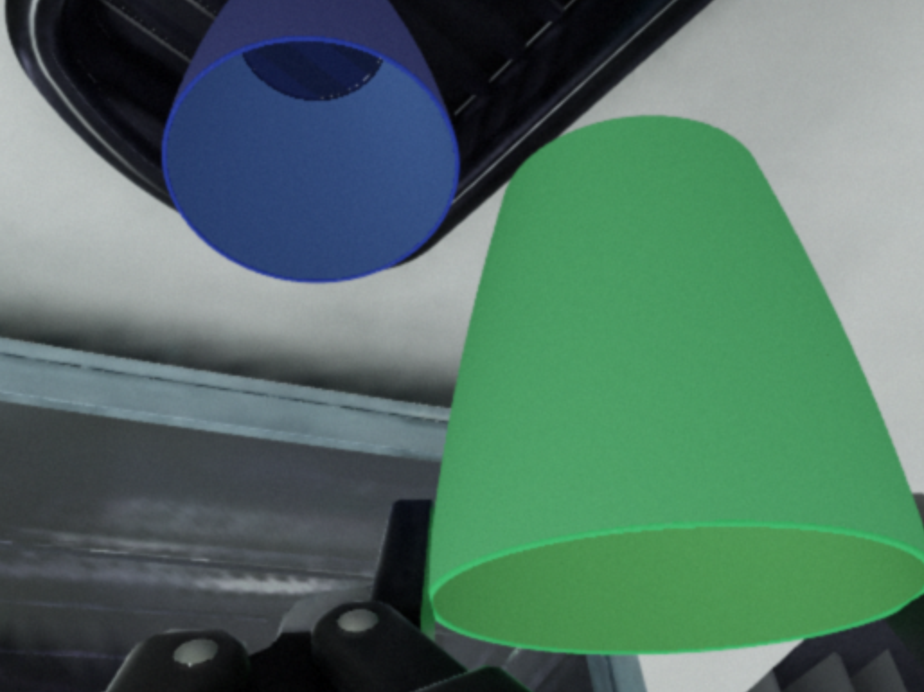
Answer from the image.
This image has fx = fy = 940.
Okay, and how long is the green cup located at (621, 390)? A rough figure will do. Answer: 10 centimetres
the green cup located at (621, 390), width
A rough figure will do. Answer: 6 centimetres
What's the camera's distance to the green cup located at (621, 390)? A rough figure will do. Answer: 13 centimetres
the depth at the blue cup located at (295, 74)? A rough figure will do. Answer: 31 centimetres
